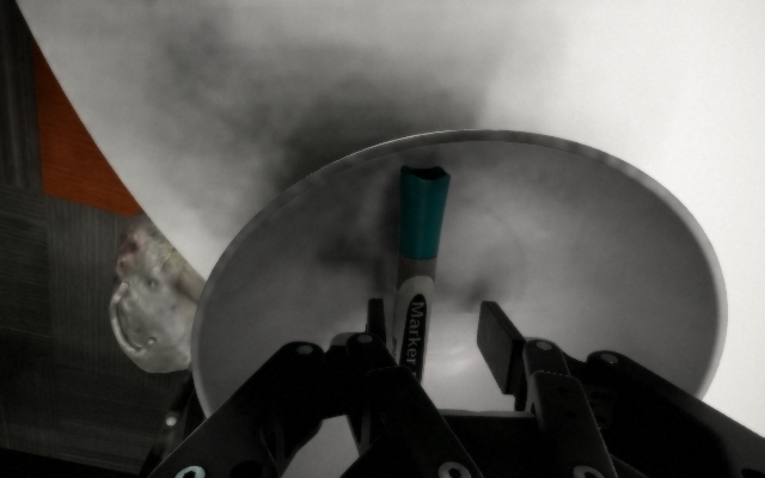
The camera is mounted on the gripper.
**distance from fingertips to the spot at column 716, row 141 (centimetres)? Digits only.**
14.3

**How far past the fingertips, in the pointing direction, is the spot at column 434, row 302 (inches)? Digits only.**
0.8

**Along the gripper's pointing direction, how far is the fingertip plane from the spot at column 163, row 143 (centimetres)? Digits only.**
1.1

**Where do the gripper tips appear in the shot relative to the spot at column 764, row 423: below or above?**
above

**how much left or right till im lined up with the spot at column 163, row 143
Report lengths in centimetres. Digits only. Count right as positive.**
-11.3

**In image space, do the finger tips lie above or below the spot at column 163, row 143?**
below

